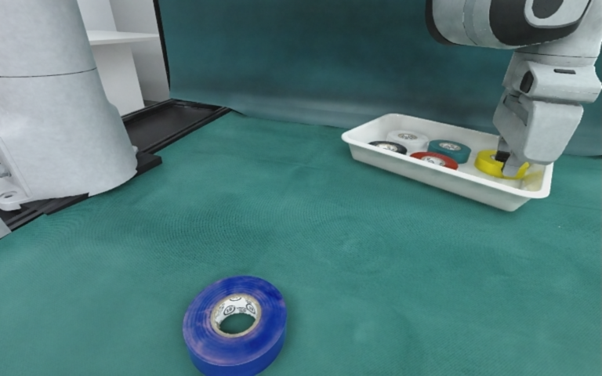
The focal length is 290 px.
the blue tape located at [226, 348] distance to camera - 193 mm
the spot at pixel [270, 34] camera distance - 631 mm
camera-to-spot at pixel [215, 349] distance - 191 mm
